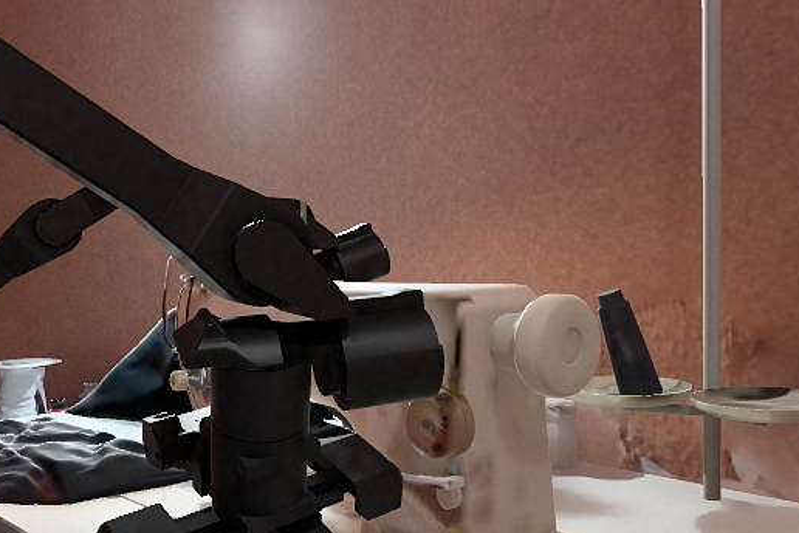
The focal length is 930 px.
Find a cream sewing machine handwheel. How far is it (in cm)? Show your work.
Pixel: (553, 332)
Edge pixels: (489, 346), (600, 346)
Apparent size = 600 − 489 = 111 px
Actual size ≈ 7.6 cm
Distance from the camera = focal length × actual size / apparent size = 930 × 7.6 / 111 = 63.7 cm
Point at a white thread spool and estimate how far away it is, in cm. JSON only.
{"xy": [19, 389], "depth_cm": 151.7}
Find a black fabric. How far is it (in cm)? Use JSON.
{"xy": [24, 448], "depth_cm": 106.0}
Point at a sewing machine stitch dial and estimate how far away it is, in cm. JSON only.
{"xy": [442, 436], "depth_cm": 62.2}
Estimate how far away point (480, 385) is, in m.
0.649
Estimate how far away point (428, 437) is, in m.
0.633
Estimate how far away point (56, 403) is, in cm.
159.2
